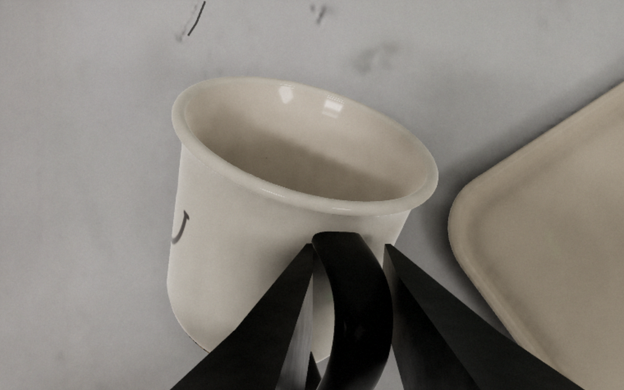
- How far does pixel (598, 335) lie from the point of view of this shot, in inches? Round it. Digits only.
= 7
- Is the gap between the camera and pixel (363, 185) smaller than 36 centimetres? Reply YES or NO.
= YES
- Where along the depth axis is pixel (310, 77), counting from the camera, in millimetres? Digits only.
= 218
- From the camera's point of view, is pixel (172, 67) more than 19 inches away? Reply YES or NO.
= NO
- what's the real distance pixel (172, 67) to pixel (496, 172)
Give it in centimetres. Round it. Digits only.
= 17
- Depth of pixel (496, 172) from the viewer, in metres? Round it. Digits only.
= 0.19
